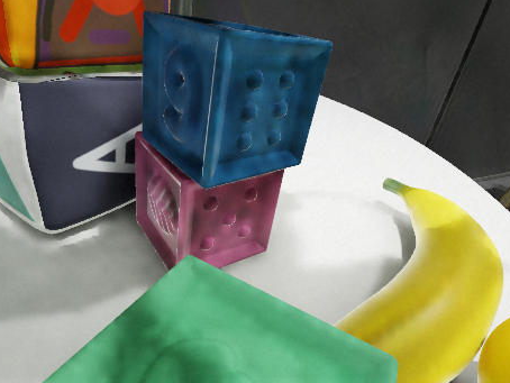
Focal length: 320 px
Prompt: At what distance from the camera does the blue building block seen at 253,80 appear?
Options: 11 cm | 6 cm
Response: 11 cm

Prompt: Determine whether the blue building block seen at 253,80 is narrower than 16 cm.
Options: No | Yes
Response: Yes

